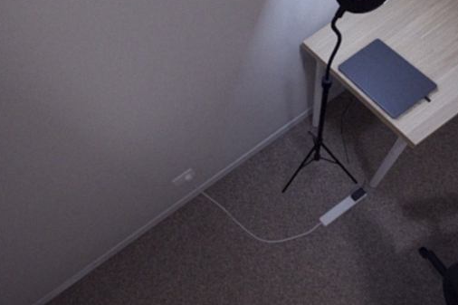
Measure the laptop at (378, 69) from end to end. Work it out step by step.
True size ≈ 29.9 cm
Edge pixels: (358, 51), (416, 103)
Size in pixels = √((416 - 358)² + (103 - 51)²) = 78 px
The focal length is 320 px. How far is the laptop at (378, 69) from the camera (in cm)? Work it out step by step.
Depth = focal length × true size / size in pixels = 320 × 29.9 / 78 = 122.7 cm
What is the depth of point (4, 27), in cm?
70.8
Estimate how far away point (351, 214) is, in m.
1.763
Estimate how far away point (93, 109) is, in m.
1.022
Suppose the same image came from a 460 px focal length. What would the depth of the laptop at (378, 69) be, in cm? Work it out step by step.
Depth = focal length × true size / size in pixels = 460 × 29.9 / 78 = 176.3 cm
